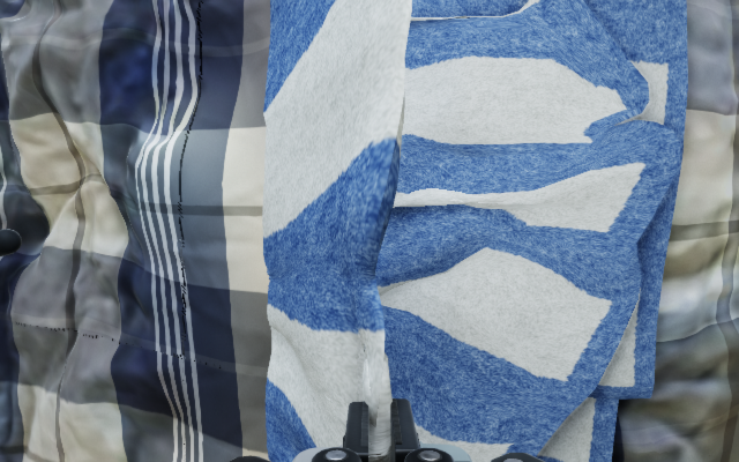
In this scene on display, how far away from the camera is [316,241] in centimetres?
19.9

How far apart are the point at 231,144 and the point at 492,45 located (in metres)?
0.23

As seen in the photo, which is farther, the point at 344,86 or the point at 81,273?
the point at 81,273

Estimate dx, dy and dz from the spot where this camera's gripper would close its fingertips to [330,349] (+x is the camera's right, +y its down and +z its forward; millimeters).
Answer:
(-17, -21, 25)

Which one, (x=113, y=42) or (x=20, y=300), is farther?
(x=20, y=300)

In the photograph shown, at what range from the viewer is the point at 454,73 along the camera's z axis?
347 millimetres

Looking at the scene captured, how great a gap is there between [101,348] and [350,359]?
443 millimetres

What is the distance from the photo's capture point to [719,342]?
36.7 centimetres

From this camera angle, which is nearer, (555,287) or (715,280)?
(555,287)

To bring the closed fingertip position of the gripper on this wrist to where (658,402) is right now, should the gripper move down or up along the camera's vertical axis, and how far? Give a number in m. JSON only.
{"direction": "down", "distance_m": 0.054}

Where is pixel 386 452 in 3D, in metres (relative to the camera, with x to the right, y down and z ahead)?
(0.005, 0.065, 0.155)

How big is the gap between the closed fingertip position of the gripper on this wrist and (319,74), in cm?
13.2

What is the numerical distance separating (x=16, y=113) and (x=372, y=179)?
543 millimetres

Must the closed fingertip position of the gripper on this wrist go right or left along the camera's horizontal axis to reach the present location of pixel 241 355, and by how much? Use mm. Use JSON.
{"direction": "left", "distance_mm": 114}

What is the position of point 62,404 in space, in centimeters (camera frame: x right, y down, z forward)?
(-31.3, 17.7, 53.6)

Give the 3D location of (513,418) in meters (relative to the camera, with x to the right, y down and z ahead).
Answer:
(0.096, 0.125, 0.350)

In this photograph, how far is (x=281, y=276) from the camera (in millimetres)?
257

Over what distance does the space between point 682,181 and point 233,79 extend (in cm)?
36.5

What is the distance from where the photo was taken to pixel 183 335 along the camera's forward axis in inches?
19.28

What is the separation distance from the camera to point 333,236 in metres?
0.18

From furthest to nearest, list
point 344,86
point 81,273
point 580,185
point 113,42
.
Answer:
point 81,273 → point 113,42 → point 580,185 → point 344,86

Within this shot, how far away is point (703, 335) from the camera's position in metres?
0.37

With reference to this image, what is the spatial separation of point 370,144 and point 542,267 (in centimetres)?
22.8

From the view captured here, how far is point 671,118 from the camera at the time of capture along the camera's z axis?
1.120 ft

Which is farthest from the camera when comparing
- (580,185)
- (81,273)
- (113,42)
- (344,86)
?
(81,273)

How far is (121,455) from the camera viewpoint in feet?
1.74

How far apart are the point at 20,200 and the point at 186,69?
273 mm
